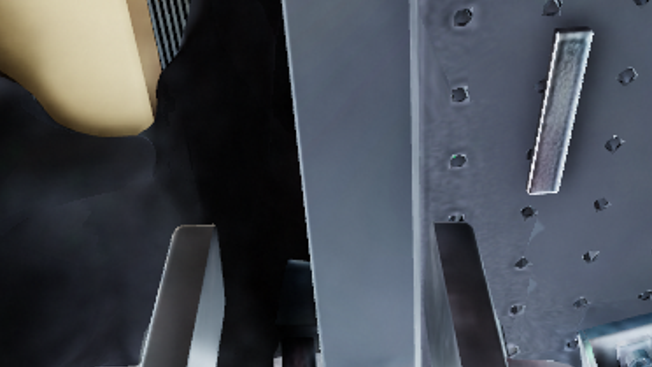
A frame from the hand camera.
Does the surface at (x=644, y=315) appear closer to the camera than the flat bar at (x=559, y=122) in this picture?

No

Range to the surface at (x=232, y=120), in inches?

13.0

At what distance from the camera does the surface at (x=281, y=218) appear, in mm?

398

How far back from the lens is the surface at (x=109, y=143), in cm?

22.3

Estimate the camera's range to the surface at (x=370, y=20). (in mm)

211

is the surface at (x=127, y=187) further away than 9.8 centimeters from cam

Yes

